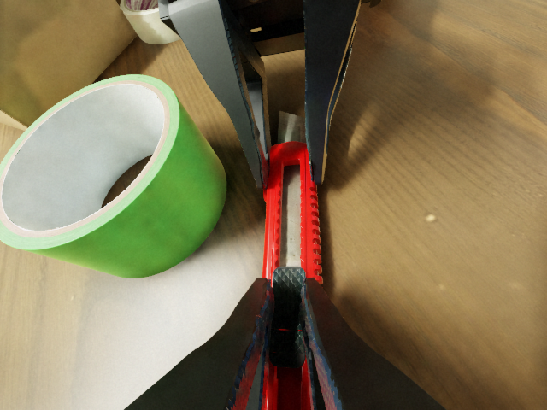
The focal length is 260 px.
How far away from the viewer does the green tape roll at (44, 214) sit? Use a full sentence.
The distance from the camera to the green tape roll at (44, 214) comes out to 12.0 centimeters.
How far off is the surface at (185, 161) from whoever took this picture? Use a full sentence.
The range from the camera to the surface at (185, 161) is 10.4 centimeters.
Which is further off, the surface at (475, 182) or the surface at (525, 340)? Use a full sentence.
Seen from the camera, of the surface at (475, 182) and the surface at (525, 340) the further one is the surface at (475, 182).
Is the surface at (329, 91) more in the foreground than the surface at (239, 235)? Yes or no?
yes
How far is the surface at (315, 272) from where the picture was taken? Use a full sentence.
From the lens, the surface at (315, 272) is about 10.3 centimeters away.
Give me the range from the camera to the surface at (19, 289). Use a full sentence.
The surface at (19, 289) lies at roughly 14.4 centimeters from the camera.
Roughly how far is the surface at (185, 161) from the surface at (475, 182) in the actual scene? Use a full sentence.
In the real scene, the surface at (185, 161) and the surface at (475, 182) are separated by 12.6 centimeters, point to point.
